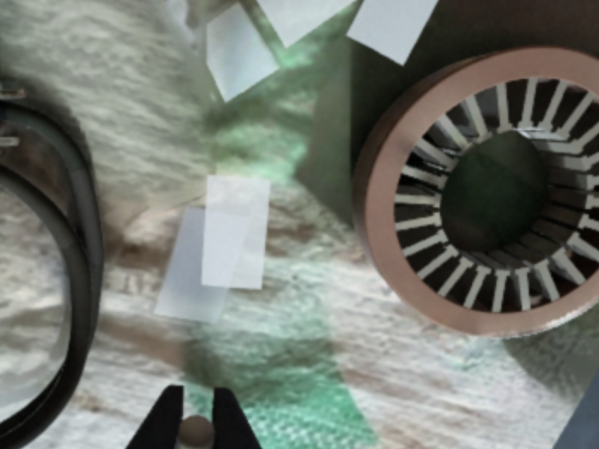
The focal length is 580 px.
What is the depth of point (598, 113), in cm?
17.8
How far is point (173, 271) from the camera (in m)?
0.211
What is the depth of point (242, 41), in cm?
19.2
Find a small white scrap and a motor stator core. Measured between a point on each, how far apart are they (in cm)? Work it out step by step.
Small white scrap: at (235, 40), depth ≈ 19.2 cm
Motor stator core: at (524, 91), depth ≈ 17.3 cm
Gap across the image ≈ 8.9 cm
Depth gap = 19.2 − 17.3 = 1.9 cm
Total distance = √(gap across the image² + depth gap²) = √(8.9² + 1.9²) = 9.1 cm
